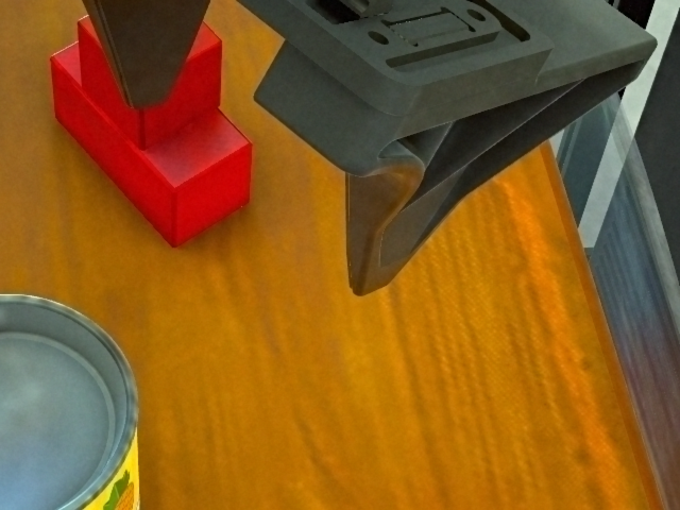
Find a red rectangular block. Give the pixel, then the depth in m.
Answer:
(220,168), 0.513 m

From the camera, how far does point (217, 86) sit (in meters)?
0.513

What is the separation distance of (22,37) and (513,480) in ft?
0.687

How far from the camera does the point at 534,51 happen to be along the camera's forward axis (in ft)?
0.933

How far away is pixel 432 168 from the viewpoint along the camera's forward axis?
339 millimetres

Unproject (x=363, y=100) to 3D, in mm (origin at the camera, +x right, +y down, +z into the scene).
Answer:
(3, -22, 254)

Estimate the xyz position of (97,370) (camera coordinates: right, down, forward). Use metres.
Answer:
(-0.060, 0.029, 0.450)

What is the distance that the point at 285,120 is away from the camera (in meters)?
0.263

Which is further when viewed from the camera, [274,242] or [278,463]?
[274,242]

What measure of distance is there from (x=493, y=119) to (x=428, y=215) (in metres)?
0.038

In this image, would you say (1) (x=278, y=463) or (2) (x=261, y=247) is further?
(2) (x=261, y=247)

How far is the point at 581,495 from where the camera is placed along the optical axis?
49.7cm

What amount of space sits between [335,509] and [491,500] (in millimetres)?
43

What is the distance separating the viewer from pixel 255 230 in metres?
0.536

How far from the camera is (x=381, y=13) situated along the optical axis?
0.870 feet

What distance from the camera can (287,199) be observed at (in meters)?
0.543

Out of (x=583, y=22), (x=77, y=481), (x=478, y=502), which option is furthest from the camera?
(x=478, y=502)

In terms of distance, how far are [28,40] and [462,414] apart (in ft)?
0.604
